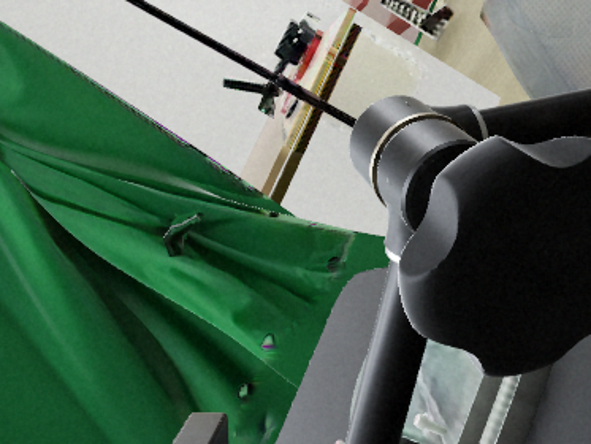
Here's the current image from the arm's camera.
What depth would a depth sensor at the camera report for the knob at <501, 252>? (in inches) 8 inches.
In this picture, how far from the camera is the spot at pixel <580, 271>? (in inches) 9 inches.
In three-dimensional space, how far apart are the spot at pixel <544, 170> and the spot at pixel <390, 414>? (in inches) 5 inches.
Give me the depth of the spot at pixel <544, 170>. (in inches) 8 inches.
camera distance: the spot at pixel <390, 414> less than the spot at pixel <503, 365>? No.
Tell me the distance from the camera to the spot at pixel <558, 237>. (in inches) 8 inches.
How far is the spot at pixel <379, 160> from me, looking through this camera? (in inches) 11 inches.
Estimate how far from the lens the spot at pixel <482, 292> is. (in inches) 8 inches.
